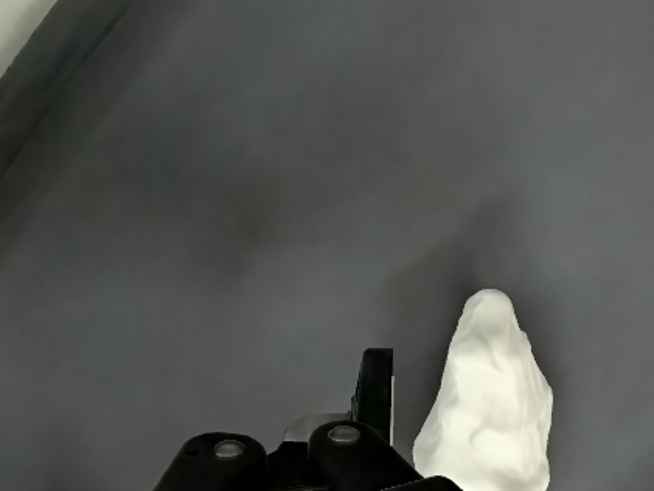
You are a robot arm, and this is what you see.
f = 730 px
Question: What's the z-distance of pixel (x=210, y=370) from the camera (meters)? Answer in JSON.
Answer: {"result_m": 0.234}

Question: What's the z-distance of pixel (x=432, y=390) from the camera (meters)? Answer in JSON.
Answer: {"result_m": 0.228}

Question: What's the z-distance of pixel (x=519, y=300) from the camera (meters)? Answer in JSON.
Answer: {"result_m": 0.217}

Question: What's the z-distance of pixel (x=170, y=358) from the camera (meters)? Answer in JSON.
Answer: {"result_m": 0.234}

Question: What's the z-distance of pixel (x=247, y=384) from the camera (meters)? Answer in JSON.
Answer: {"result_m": 0.234}

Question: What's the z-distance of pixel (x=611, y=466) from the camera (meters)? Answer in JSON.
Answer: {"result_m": 0.229}

